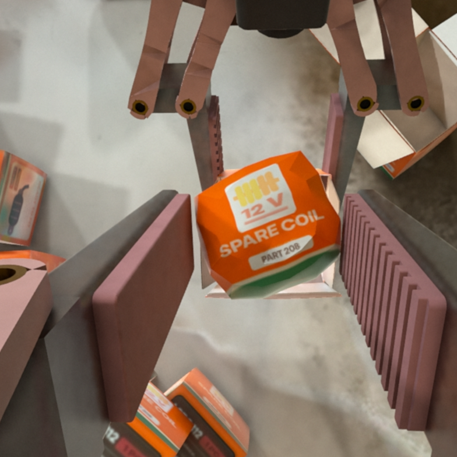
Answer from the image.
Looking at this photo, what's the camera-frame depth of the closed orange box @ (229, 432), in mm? Approx. 227 mm.
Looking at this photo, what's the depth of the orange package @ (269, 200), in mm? Approx. 99 mm.
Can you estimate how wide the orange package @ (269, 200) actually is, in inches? Approx. 1.2 in.
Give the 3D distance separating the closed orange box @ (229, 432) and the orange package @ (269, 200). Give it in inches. Approx. 6.3 in.
